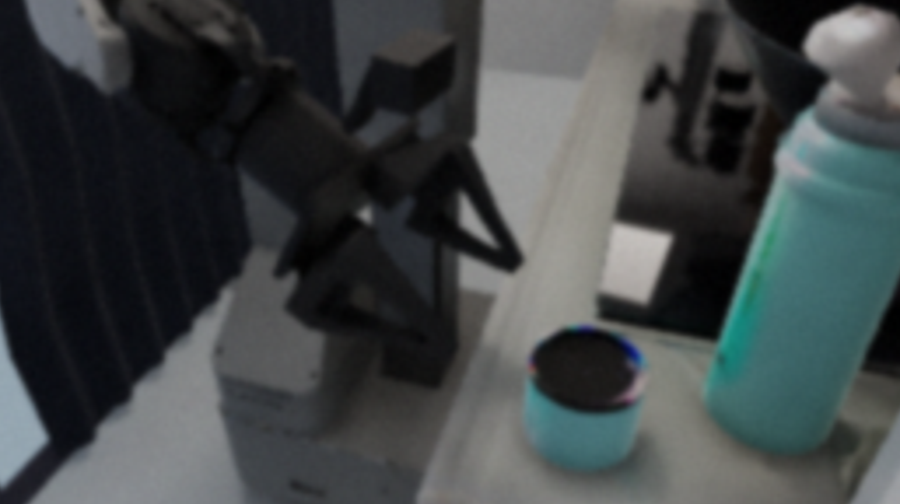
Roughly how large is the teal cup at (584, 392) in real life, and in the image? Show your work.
Physical size ≈ 7.7 cm
Edges: (575, 468), (593, 329)
Size in the image = √((593 − 575)² + (468 − 329)²) = 140 px
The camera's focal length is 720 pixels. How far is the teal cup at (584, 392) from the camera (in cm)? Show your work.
Depth = focal length × physical size ÷ size in the image = 720 × 7.7 ÷ 140 = 39.6 cm
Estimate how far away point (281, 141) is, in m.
0.369
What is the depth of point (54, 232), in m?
1.337
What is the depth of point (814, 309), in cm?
33.7
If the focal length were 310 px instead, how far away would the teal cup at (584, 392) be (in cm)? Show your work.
Depth = focal length × physical size ÷ size in the image = 310 × 7.7 ÷ 140 = 17.1 cm
